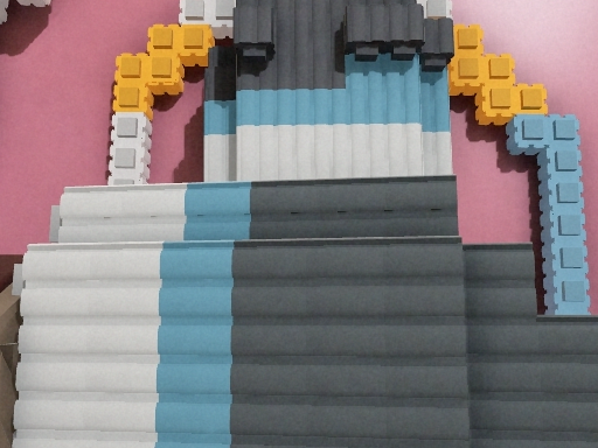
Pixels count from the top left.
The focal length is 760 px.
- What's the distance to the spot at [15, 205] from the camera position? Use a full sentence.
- The distance from the camera to the spot at [15, 205] is 14.4 centimetres.
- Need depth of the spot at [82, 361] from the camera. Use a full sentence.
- The z-distance from the camera to the spot at [82, 361] is 5.9 centimetres.
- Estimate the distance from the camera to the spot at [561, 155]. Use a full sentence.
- The estimated depth of the spot at [561, 155] from the camera is 13.7 centimetres.
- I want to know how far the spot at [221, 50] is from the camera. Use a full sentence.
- The spot at [221, 50] lies at roughly 12.9 centimetres from the camera.
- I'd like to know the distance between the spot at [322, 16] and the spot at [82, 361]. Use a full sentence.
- distance from the spot at [322, 16] to the spot at [82, 361] is roughly 7.6 centimetres
